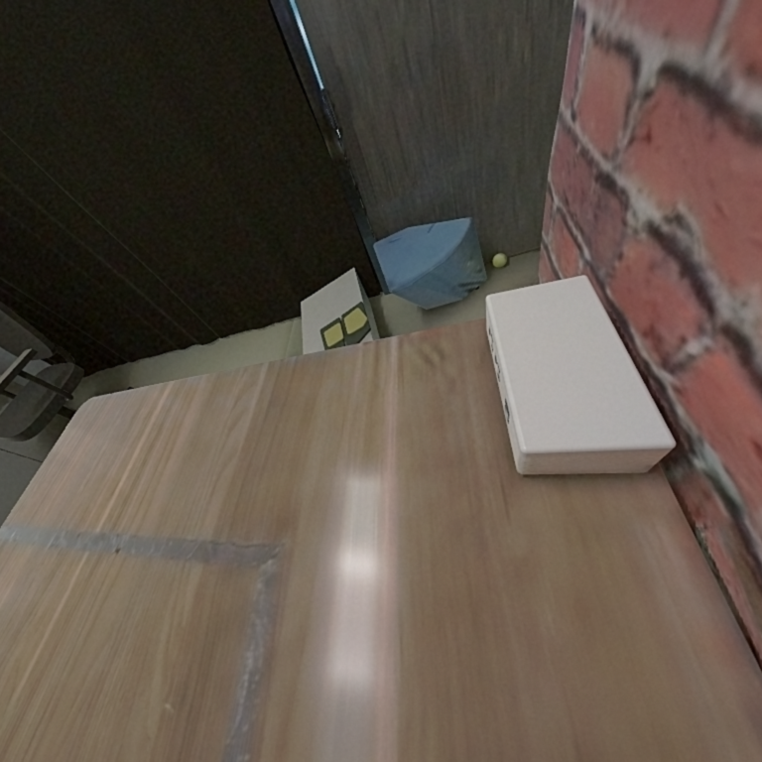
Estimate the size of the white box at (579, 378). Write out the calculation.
Actual size ~ 14.2 cm
Opposite edges: (558, 280), (599, 473)
Apparent size = sqrt((599 - 558)**2 + (473 - 280)**2) = 197 px
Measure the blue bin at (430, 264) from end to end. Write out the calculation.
Actual size ~ 36.5 cm
Opposite edges: (421, 225), (443, 304)
Apparent size = sqrt((443 - 421)**2 + (304 - 225)**2) = 82 px
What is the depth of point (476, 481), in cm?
22.7
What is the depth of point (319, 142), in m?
1.16
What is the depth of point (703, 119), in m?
0.14
